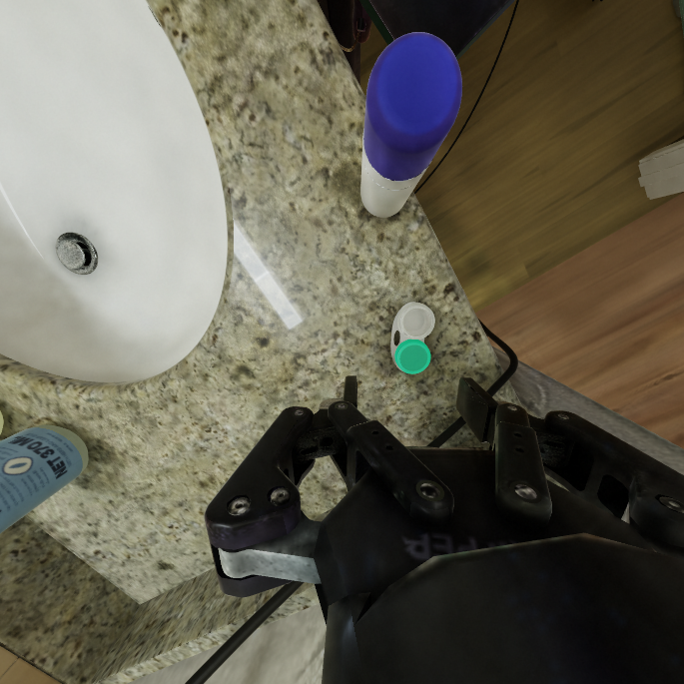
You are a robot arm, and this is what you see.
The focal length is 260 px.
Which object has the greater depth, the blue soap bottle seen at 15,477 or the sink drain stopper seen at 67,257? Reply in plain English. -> Of the blue soap bottle seen at 15,477 and the sink drain stopper seen at 67,257, the more distant from the viewpoint is the sink drain stopper.
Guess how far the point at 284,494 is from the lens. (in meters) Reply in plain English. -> The point at 284,494 sits 0.069 m from the camera.
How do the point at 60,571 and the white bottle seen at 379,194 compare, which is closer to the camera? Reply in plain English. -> Of the point at 60,571 and the white bottle seen at 379,194, the camera is closer to the white bottle seen at 379,194.
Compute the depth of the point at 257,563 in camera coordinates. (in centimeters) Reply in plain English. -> Relative to the camera, the point at 257,563 sits at a depth of 6.5 cm.
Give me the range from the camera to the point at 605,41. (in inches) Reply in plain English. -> From the lens, the point at 605,41 is about 32.3 in away.
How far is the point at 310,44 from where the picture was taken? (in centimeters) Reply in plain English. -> Along the camera's viewing axis, the point at 310,44 is 19.2 cm out.
